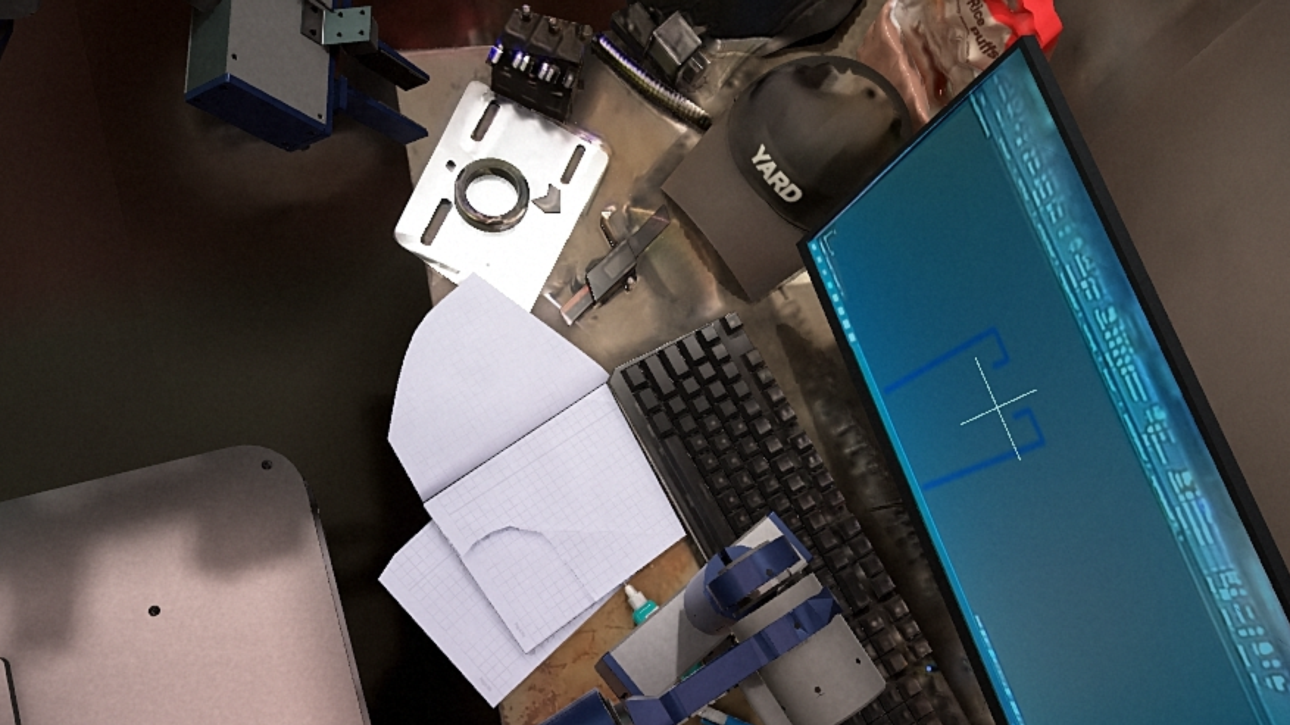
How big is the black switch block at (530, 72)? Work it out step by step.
True size ≈ 8.5 cm
Edges: (520, 104), (550, 17)
Size in the image = sqrt((550 - 520)^2 + (104 - 17)^2) = 92 px
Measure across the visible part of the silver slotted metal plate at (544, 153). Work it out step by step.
True size ≈ 14.5 cm
Edges: (428, 162), (569, 236)
Size in the image = sqrt((569 - 428)^2 + (236 - 162)^2) = 159 px
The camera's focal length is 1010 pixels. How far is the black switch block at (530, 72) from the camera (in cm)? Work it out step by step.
Depth = focal length * true size / size in the image = 1010 * 8.5 / 92 = 93.3 cm
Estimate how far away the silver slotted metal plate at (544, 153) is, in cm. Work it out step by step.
Depth = focal length * true size / size in the image = 1010 * 14.5 / 159 = 92.1 cm
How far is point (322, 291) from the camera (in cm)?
164.9
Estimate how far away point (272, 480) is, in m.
1.23
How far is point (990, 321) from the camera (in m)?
0.71
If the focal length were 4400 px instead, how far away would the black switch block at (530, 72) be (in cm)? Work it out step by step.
Depth = focal length * true size / size in the image = 4400 * 8.5 / 92 = 406.5 cm
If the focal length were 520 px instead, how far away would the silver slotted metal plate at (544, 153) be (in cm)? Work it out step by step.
Depth = focal length * true size / size in the image = 520 * 14.5 / 159 = 47.4 cm
